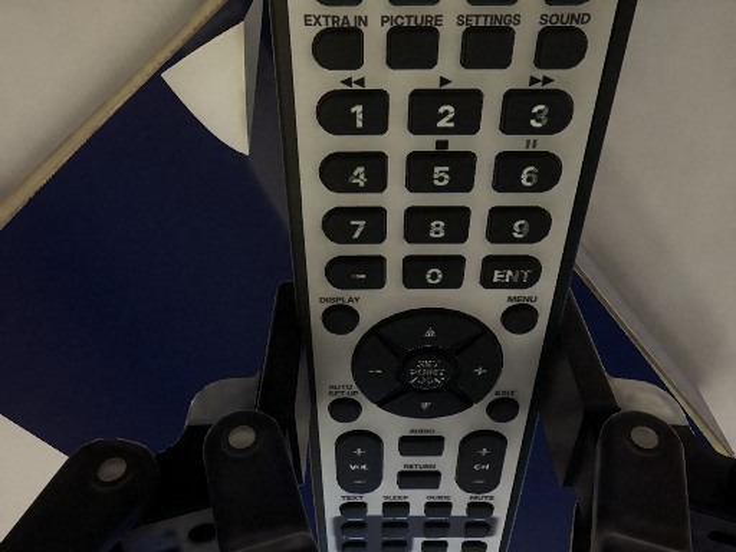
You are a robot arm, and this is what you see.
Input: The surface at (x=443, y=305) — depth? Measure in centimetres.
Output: approximately 11.8 centimetres
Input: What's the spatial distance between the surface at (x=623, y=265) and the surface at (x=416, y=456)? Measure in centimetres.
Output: approximately 13.6 centimetres
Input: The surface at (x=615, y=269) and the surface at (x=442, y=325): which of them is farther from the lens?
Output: the surface at (x=615, y=269)
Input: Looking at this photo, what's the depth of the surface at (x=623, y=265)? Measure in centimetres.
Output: approximately 23.9 centimetres
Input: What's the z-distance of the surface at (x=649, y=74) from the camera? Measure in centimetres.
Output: approximately 19.6 centimetres
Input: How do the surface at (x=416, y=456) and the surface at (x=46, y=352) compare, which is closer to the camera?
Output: the surface at (x=416, y=456)
